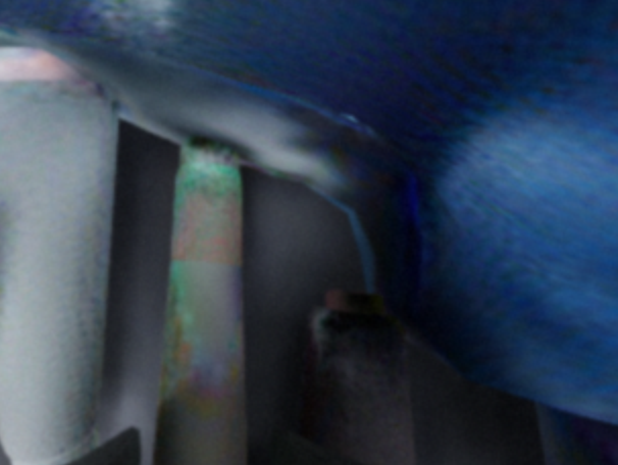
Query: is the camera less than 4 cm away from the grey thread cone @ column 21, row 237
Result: No
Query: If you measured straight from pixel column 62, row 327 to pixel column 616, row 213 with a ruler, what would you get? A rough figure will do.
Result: ~11 cm
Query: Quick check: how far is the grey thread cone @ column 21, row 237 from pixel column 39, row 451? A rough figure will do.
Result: ~6 cm
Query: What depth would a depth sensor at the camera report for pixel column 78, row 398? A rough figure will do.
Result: ~10 cm
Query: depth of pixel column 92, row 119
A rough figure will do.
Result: ~9 cm
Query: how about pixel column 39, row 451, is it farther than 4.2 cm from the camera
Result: Yes
